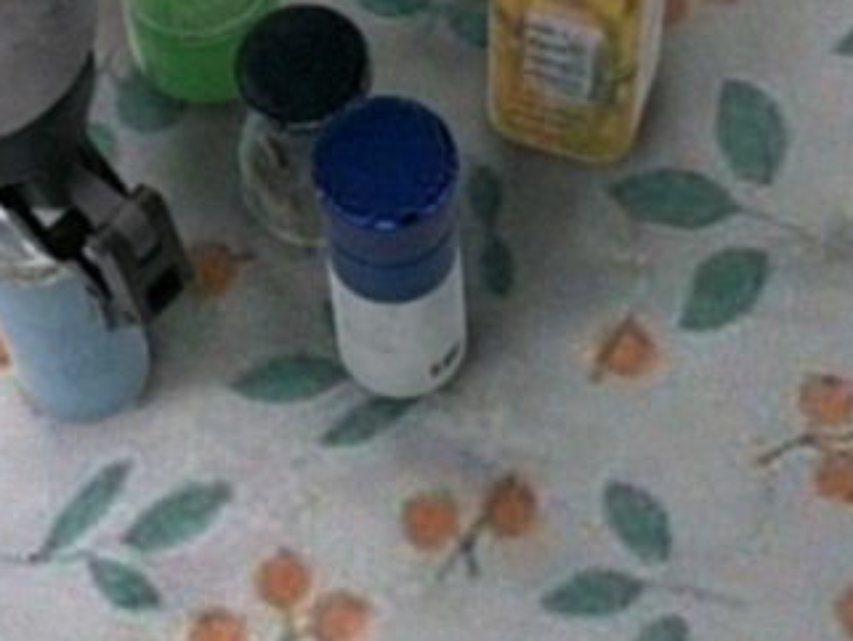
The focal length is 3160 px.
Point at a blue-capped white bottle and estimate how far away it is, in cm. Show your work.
Position in the image: (421, 309)
Edge pixels: (334, 309), (461, 296)
Span in pixels = sqrt((461 - 334)^2 + (309 - 296)^2) = 128 px
Real span ≈ 4.6 cm
Distance from the camera = focal length * real span / span in pixels = 3160 * 4.6 / 128 = 113.6 cm
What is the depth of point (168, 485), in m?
1.19
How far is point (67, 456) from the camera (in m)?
1.20
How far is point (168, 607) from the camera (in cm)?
117.2
